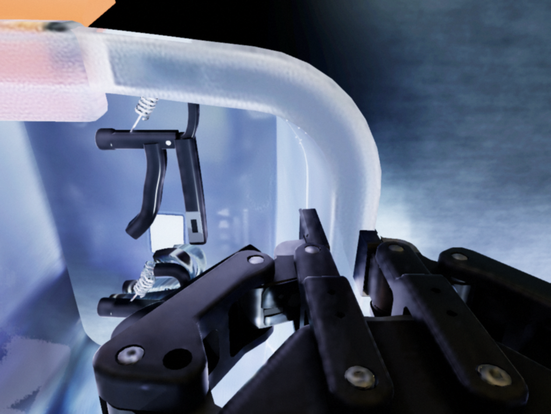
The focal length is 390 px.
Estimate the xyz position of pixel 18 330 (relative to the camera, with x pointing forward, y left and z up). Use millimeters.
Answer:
(338, 221, -105)

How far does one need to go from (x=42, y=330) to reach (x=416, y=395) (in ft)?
1.292

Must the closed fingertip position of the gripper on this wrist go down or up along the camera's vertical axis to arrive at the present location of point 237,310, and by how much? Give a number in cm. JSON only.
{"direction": "down", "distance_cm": 2.4}

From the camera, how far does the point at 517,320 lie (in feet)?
0.355

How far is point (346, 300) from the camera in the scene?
94 mm

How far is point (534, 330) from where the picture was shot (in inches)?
4.45

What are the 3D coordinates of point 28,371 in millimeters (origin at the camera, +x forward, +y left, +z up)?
(355, 223, -148)

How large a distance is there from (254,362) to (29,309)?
232 mm

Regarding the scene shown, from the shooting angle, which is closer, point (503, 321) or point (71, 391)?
point (503, 321)

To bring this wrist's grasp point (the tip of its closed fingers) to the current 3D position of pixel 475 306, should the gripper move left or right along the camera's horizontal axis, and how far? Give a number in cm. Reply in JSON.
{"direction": "right", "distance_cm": 4.2}

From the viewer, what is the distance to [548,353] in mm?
112

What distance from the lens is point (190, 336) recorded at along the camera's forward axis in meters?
0.087

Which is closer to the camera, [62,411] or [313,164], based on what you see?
[313,164]

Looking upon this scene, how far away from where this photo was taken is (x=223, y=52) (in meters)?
0.114

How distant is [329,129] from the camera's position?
0.126 meters

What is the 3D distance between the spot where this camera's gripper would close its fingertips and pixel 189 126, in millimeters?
188

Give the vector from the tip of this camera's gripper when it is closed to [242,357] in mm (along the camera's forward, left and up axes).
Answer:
(286, 61, -165)

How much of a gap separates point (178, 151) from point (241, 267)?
0.229 metres

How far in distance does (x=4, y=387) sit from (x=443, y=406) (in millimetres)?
375

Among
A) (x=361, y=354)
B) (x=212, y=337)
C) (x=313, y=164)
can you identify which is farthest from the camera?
(x=313, y=164)

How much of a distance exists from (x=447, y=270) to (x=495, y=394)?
55 mm

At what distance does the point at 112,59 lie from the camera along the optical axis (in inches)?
4.53

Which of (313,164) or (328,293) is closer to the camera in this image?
(328,293)

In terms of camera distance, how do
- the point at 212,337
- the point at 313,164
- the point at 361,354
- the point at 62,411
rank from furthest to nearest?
1. the point at 62,411
2. the point at 313,164
3. the point at 212,337
4. the point at 361,354

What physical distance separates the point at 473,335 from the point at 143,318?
0.240 ft

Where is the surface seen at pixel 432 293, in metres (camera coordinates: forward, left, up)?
(0.097, -0.039, -0.021)

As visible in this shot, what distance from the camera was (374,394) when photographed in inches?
2.69
